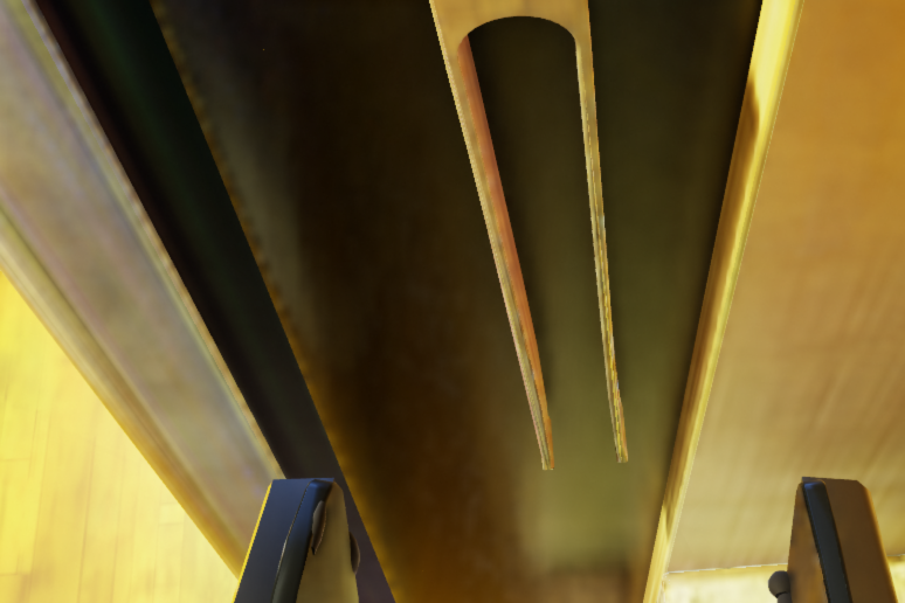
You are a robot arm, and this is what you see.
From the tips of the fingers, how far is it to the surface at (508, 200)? 15.0 centimetres
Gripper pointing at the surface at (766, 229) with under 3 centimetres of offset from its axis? no
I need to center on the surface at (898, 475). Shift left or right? right
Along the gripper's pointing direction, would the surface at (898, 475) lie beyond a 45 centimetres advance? no
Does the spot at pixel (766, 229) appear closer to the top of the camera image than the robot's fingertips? yes
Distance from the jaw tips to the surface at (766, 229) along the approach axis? 12.6 centimetres
